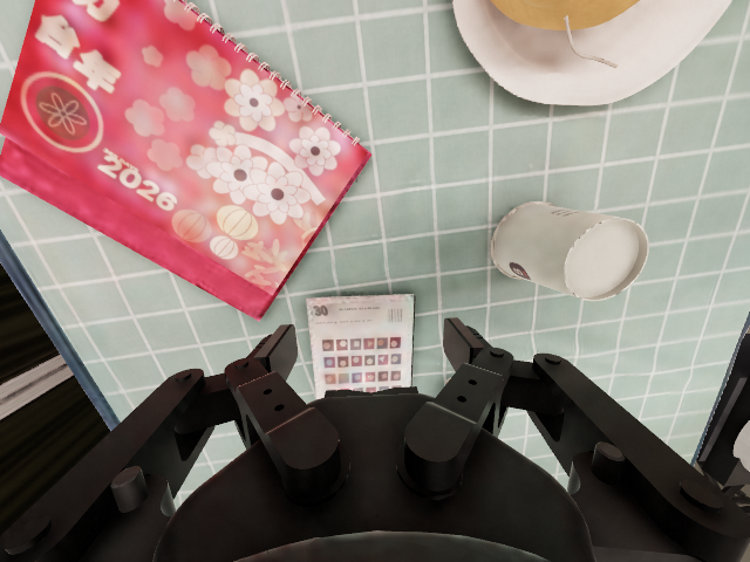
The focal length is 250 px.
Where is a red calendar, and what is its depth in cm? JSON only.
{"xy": [81, 96], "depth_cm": 16.9}
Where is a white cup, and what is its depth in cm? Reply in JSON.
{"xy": [571, 265], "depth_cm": 16.3}
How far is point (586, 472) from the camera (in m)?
0.06
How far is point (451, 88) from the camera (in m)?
0.19
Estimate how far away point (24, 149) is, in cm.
18.0
